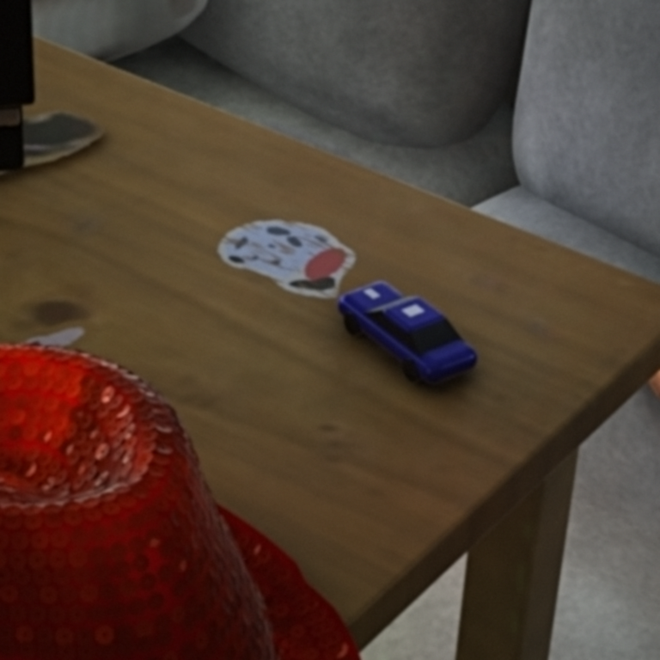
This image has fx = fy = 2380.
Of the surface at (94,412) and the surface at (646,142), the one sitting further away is the surface at (646,142).
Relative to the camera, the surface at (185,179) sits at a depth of 107.2 centimeters.
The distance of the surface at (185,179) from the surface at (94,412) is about 32.8 centimeters.
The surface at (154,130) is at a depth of 110.7 centimeters.
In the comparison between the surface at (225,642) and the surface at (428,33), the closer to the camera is the surface at (225,642).
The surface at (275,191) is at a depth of 106.7 centimeters.
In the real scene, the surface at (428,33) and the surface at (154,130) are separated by 93.2 centimeters, point to point.
